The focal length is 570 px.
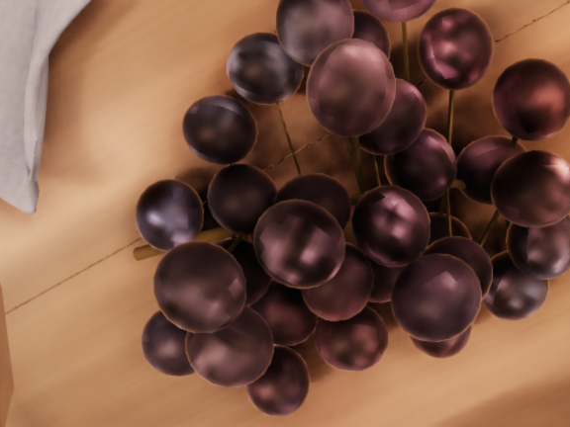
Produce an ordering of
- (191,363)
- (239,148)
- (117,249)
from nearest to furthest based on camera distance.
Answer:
(191,363), (239,148), (117,249)

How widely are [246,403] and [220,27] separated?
11.4 cm

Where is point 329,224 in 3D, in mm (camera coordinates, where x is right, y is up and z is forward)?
(9, -2, 116)

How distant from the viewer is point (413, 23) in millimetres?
153

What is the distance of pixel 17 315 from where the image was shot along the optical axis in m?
0.179

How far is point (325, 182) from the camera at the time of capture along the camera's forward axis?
0.449 feet

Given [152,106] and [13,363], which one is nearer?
[152,106]

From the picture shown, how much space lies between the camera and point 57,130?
0.166 metres

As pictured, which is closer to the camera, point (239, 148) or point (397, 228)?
point (397, 228)

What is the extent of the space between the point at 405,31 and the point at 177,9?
0.208 ft

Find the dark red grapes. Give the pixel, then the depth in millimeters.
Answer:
(228,324), 119 millimeters

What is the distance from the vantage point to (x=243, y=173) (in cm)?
14.7

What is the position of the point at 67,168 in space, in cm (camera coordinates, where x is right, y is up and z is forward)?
(-6.3, 1.3, 16.8)

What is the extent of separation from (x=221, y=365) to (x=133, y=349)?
6.8 centimetres

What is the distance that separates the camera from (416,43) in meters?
0.154

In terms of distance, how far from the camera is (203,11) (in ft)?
0.513

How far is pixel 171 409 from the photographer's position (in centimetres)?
18.3
